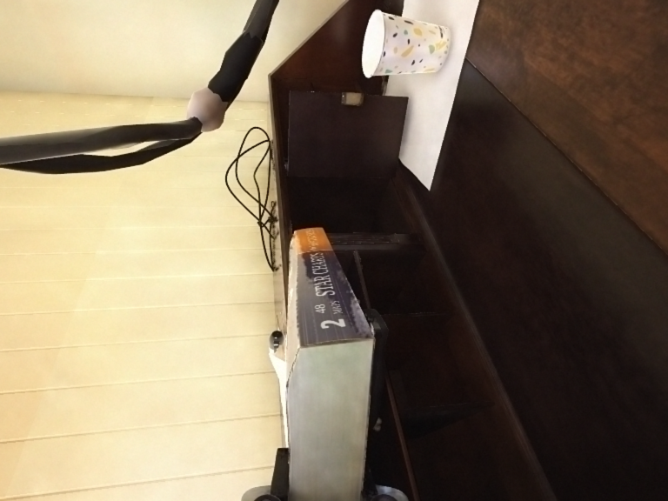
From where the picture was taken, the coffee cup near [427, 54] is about 0.49 m away.
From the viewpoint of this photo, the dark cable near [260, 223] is 0.63 m away.
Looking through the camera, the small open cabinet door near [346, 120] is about 0.60 m away.
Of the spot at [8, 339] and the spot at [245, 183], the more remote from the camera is the spot at [245, 183].
